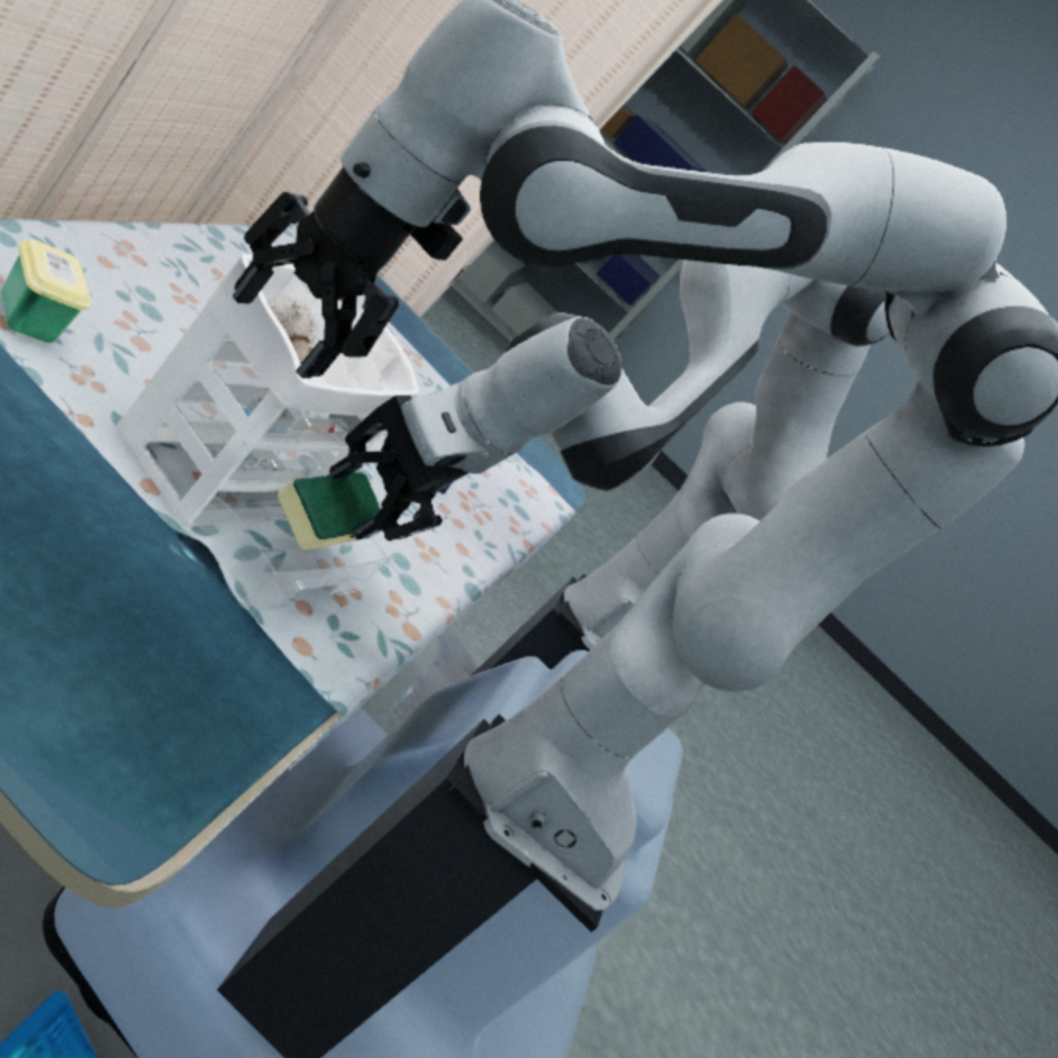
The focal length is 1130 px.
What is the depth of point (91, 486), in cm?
112.8
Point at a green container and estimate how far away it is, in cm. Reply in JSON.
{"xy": [22, 302], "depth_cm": 120.5}
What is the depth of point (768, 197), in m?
0.82
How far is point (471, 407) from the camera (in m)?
1.07
